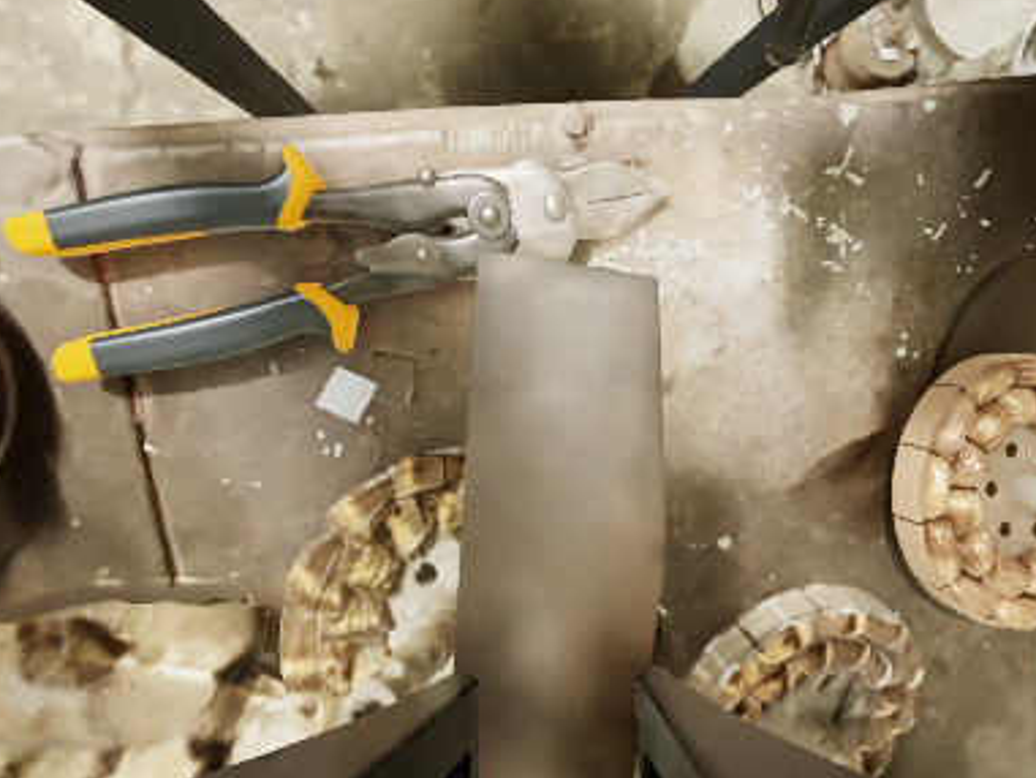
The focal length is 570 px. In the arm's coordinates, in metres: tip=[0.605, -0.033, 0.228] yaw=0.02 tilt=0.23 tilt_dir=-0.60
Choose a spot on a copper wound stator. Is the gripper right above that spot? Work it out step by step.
Copper wound stator: at (1015, 466)
Going straight down, the gripper lands at: (506, 424)
Offset right in the image ≈ 0.261 m
Offset up in the image ≈ -0.027 m
Image right, in the arm's axes = (cos(yaw), sin(yaw)) = (cos(0.02), sin(0.02)) = (1.000, 0.020)
Image up, in the arm's axes = (-sin(yaw), cos(yaw)) = (-0.020, 1.000)
Move = offset right × image right + offset up × image up = 0.261 × (1.000, 0.020) + (-0.027) × (-0.020, 1.000) = (0.262, -0.022) m
Target = tip + move = (0.605, -0.033) + (0.262, -0.022) = (0.867, -0.055) m
Length of the move = √(0.262² + (-0.022)²) = 0.263 m
Lined up (within 0.02 m)? 0.263 ≥ 0.02, so no
